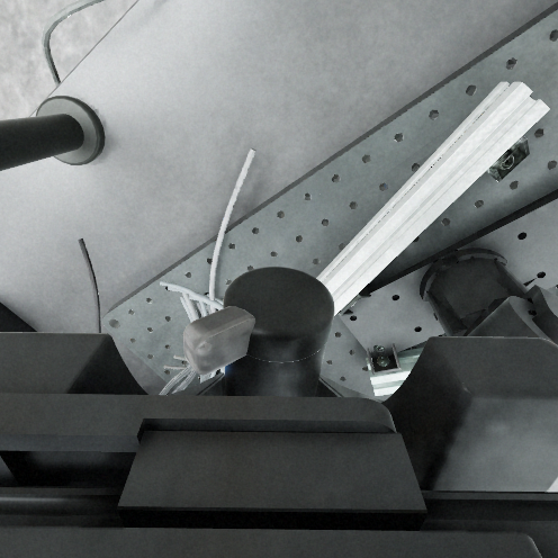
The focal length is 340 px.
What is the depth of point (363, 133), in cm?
24.9
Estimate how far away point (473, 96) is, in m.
0.218
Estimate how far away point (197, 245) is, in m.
0.303
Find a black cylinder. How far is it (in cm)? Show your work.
Position in the image: (264, 326)
Endpoints: (184, 329), (330, 332)
Apparent span = √((330 − 184)² + (332 − 329)²) = 146 px
Actual span ≈ 4.8 cm
Distance = focal length × actual span / apparent span = 340 × 4.8 / 146 = 11.2 cm
